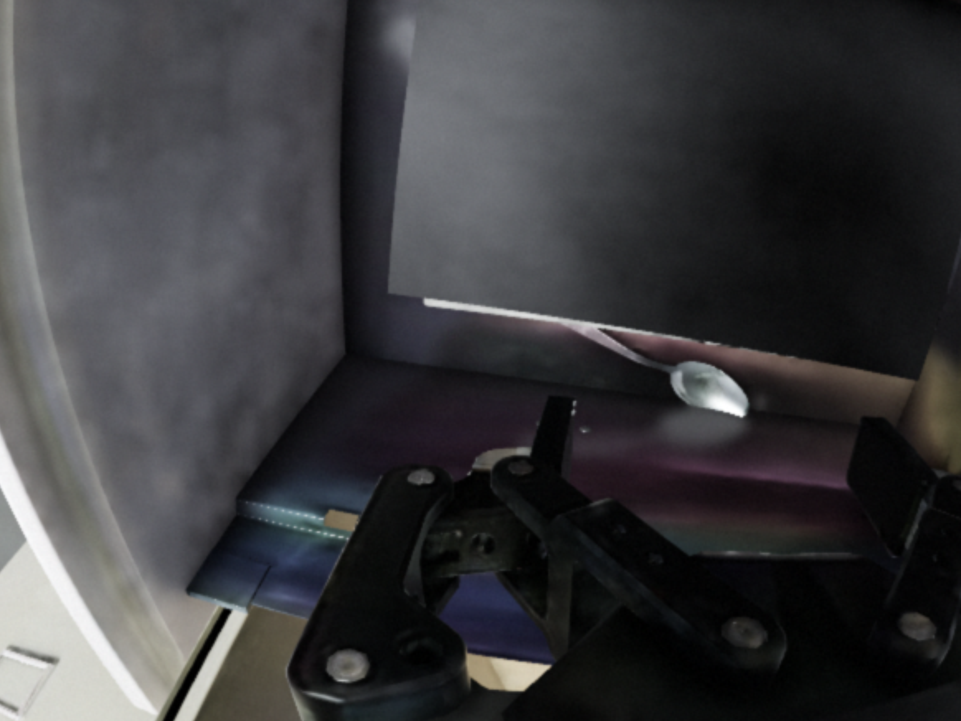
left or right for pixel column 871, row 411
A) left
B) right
B) right

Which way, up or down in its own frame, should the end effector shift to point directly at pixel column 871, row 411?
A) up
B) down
B) down

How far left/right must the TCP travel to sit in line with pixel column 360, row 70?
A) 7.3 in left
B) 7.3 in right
A) 7.3 in left

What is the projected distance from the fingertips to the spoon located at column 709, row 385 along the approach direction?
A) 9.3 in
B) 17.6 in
A) 9.3 in

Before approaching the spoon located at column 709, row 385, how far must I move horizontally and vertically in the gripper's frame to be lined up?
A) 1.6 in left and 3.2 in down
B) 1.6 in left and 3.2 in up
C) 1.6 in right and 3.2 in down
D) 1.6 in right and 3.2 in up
C) 1.6 in right and 3.2 in down

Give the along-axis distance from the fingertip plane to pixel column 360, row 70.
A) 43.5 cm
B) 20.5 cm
B) 20.5 cm

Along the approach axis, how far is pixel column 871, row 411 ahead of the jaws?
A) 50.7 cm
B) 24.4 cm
B) 24.4 cm

